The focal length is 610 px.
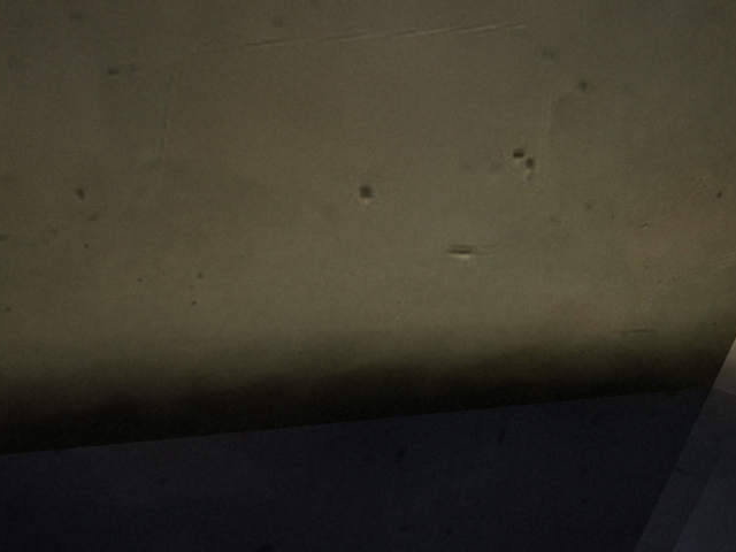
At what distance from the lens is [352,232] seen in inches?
14.14

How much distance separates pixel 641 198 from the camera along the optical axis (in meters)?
0.407

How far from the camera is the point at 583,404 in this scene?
49.1 cm

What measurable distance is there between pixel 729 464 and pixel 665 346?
5.78 inches

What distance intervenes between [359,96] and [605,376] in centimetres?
30.5

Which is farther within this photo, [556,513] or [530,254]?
[556,513]

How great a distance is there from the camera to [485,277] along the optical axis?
1.320ft

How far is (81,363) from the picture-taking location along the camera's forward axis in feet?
1.152

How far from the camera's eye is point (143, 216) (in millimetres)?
321

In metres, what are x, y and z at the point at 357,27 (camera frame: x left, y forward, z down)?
(0.005, 0.305, -0.124)

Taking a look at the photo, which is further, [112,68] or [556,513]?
[556,513]

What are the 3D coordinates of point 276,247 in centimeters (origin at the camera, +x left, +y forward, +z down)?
(5.2, 35.0, -1.6)

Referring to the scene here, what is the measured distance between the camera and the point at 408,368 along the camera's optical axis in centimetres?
42.1

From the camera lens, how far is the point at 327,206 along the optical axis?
1.137 ft

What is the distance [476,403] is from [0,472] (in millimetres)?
314

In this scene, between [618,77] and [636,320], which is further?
[636,320]

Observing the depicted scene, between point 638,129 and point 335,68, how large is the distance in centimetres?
19.8

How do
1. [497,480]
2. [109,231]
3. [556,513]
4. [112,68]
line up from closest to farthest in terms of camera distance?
[112,68], [109,231], [497,480], [556,513]

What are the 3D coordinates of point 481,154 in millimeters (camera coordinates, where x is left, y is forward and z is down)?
(-66, 358, -71)

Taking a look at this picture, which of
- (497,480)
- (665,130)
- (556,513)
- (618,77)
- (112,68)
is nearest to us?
(112,68)

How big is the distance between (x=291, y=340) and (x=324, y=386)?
0.046 metres

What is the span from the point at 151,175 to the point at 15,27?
0.275ft

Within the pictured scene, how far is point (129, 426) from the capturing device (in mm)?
380
